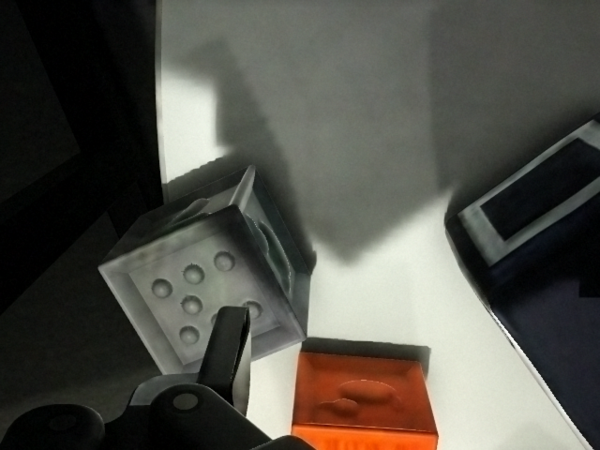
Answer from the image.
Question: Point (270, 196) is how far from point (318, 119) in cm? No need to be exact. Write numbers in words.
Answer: Four centimetres

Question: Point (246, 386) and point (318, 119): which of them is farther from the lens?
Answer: Point (318, 119)

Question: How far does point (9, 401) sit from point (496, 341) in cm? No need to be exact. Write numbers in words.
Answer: One hundred eleven centimetres

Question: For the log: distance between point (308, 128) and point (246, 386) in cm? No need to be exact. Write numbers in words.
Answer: Fifteen centimetres

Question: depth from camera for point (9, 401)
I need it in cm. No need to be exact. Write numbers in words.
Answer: One hundred nineteen centimetres

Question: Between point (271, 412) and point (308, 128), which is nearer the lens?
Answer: Point (308, 128)

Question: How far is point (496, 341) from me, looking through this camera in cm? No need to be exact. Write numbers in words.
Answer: Twenty-nine centimetres

